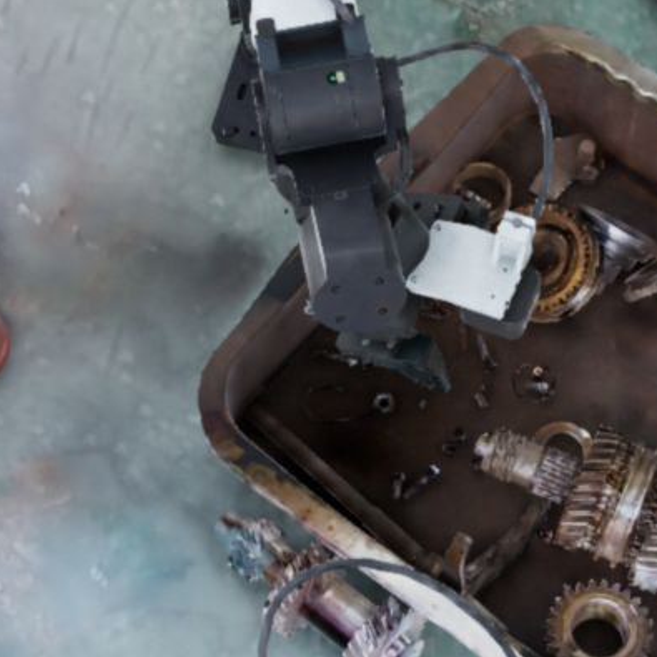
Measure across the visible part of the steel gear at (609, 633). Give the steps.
True span ~ 7.6 cm
Edge pixels: (545, 633), (653, 633)
Span in pixels = 653 - 545 = 108 px
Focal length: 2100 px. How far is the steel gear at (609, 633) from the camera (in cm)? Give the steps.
Depth = focal length * true span / span in pixels = 2100 * 7.6 / 108 = 147.8 cm
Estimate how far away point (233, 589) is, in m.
1.557
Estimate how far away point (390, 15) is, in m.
1.733
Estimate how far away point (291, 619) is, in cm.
150.2
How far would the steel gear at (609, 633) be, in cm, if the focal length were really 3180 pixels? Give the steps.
Depth = focal length * true span / span in pixels = 3180 * 7.6 / 108 = 223.8 cm
